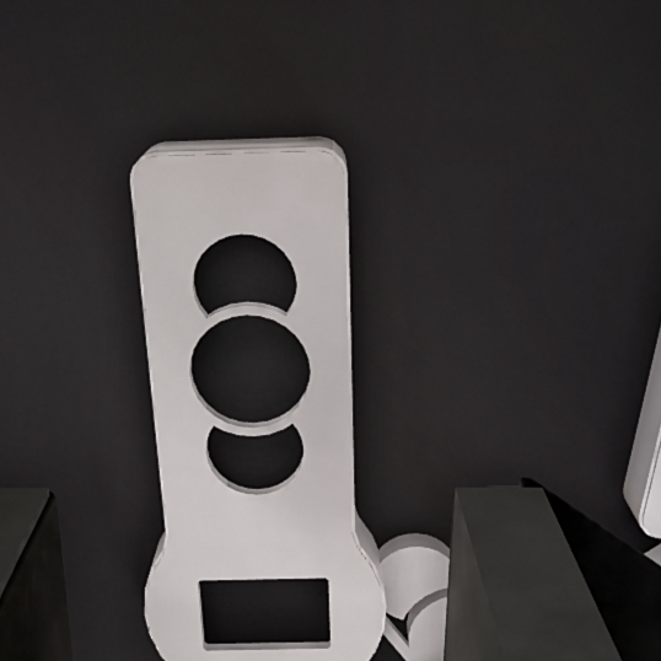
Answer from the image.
So is the white perforated slab at (195, 191) further from the camera than 4 cm, would you say?
A. Yes B. No
A
Report the depth value at the surface at (183, 511).
A. 6 cm B. 10 cm
B
distance the surface at (90, 516) and the white perforated slab at (195, 191)
A. 2 cm B. 4 cm
B
